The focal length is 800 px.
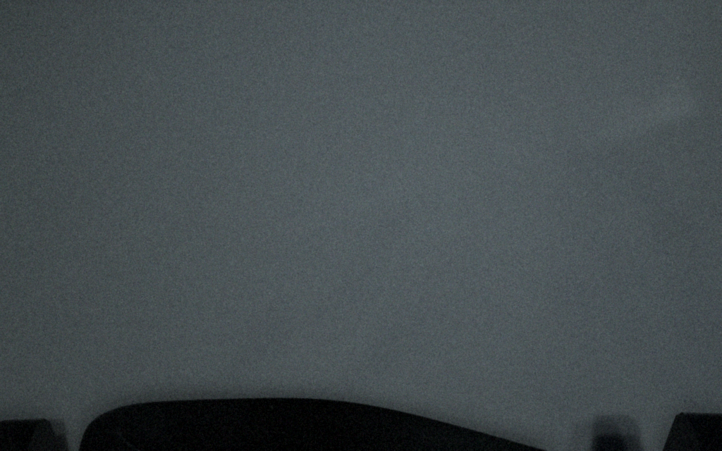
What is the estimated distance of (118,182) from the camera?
0.402 ft

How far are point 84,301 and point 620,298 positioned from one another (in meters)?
0.083

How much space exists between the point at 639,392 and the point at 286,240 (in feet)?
0.197

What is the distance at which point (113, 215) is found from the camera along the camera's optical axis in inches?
4.80

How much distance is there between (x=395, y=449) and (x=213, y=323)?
0.109 ft

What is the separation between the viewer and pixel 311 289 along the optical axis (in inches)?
4.84

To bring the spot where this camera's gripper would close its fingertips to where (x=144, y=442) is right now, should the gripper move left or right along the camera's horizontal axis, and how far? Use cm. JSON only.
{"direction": "left", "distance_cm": 3.0}

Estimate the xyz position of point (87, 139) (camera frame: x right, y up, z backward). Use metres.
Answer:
(-0.042, 0.013, -0.123)

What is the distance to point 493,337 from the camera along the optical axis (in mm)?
124

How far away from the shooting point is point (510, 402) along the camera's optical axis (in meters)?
0.123

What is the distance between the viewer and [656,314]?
0.417 feet

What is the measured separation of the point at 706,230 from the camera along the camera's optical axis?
129mm

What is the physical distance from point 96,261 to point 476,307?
59 mm

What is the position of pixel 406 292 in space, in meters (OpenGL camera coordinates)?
(0.007, -0.010, -0.124)

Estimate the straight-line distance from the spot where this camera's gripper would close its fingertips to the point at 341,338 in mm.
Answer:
10

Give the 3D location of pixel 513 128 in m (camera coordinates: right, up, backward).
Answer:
(0.025, 0.016, -0.129)

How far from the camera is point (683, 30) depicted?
13.3 cm

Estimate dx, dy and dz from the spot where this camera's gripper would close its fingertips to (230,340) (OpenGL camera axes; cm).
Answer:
(-2.0, 0.7, -0.4)

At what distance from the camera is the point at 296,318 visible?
0.122 metres

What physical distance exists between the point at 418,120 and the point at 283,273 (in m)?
0.032

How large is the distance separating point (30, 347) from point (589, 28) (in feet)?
0.331
